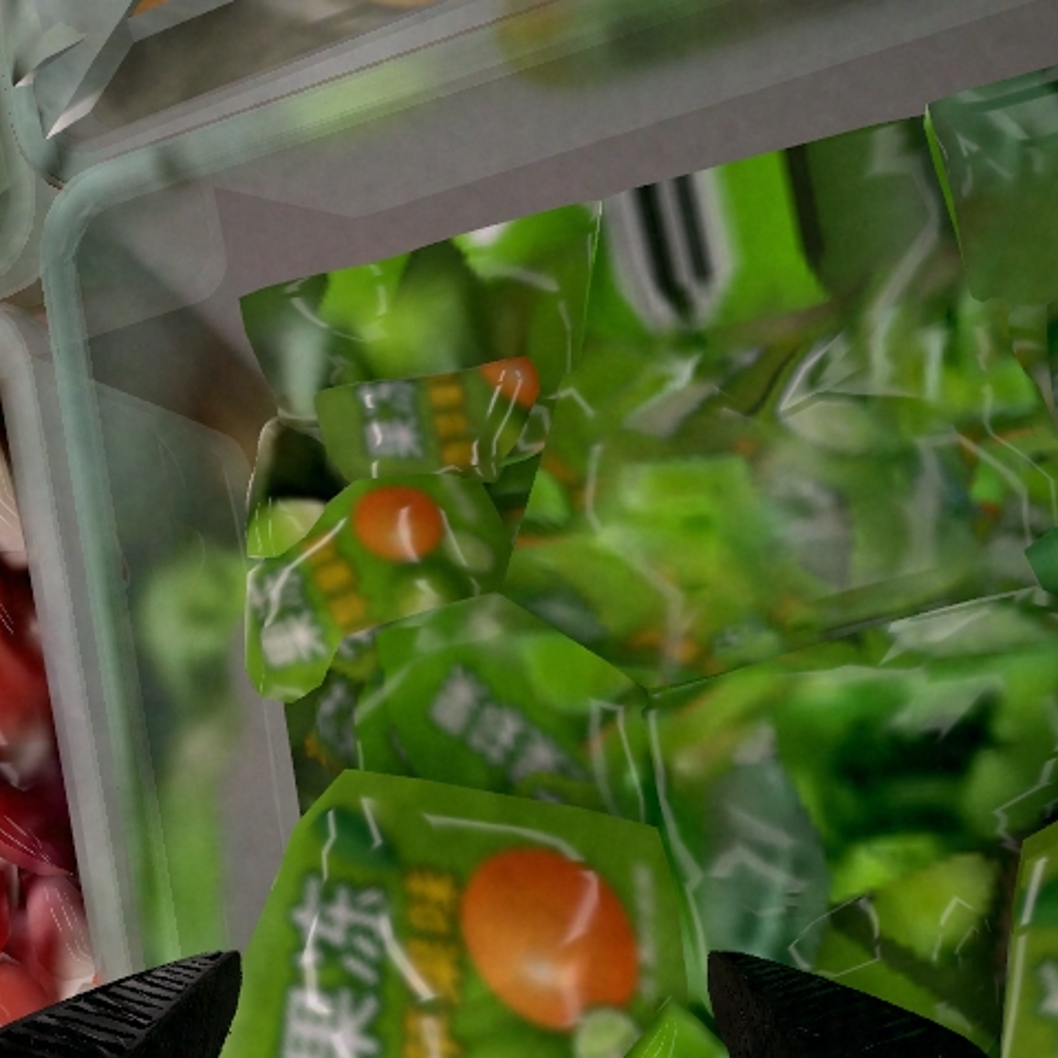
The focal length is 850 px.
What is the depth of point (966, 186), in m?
0.179
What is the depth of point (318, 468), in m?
0.236
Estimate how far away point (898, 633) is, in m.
0.186
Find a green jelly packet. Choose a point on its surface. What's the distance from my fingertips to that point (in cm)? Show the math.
Where the fingertips would meet: pixel (474, 926), depth: about 19.1 cm
Green jelly packet: pixel (486, 347), depth: about 22.6 cm
Ahead = object depth - fingertip depth = 22.6 - 19.1 = 3.5 cm
Right of the fingertips: about 0.3 cm
Down from the fingertips: about -13.8 cm
Total distance = sqrt(ahead^2 + right^2 + down^2) = sqrt(3.5^2 + 0.3^2 + (-13.8)^2) = 14.2 cm
